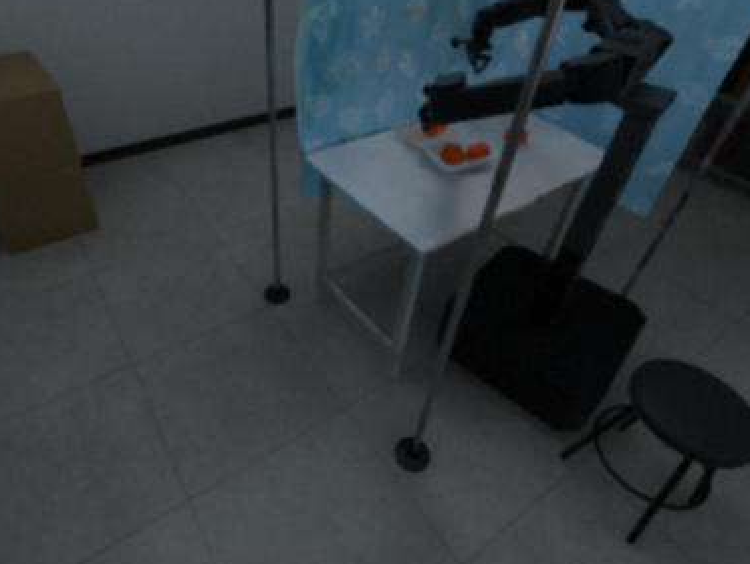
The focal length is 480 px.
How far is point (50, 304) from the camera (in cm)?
210.9
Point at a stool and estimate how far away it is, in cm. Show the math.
Position in the image: (697, 396)
Opposite edges: (617, 480), (730, 385)
Size in pixels = sqrt((730 - 617)^2 + (480 - 385)^2) = 148 px
Physical size: about 42.1 cm
Depth = focal length * physical size / size in pixels = 480 * 42.1 / 148 = 136.5 cm
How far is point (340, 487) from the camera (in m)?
1.57
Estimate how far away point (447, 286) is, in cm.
230.7
